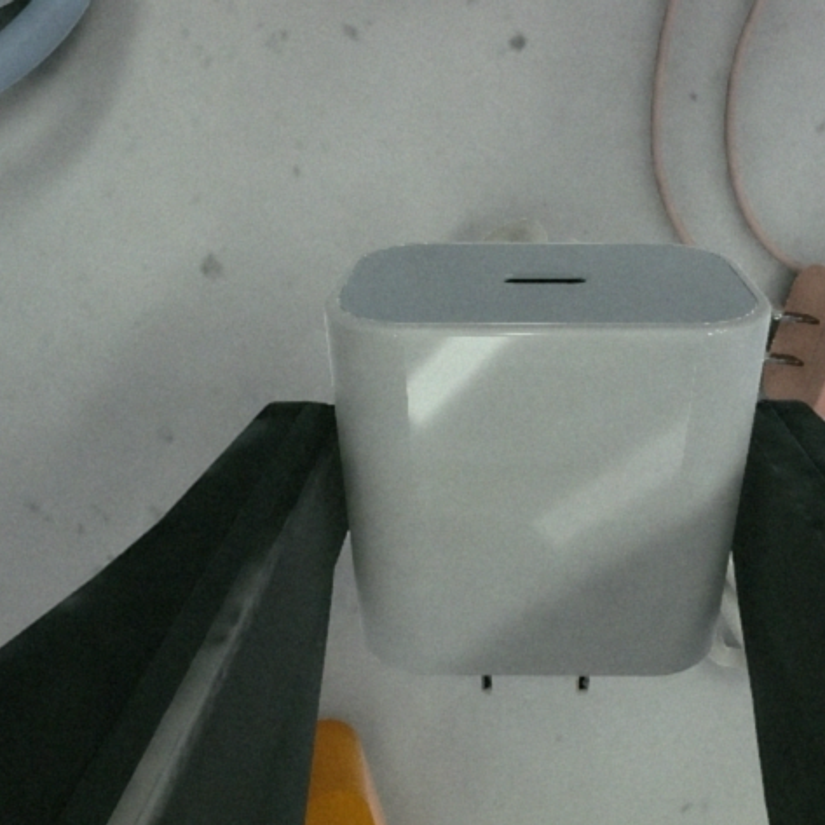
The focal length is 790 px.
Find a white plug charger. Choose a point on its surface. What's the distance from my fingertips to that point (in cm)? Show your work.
Where the fingertips would meet: at (536, 498), depth ≈ 9.7 cm
White plug charger: at (508, 419), depth ≈ 7.2 cm
Ahead = object depth − fingertip depth = 7.2 − 9.7 = -2.5 cm
Right of the fingertips ≈ -0.4 cm
Down from the fingertips ≈ -1.0 cm
Distance = √(ahead² + right² + down²) = √((-2.5)² + (-0.4)² + (-1.0)²) = 2.7 cm
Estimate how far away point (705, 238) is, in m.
0.229
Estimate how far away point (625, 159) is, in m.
0.215
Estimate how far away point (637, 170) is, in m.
0.217
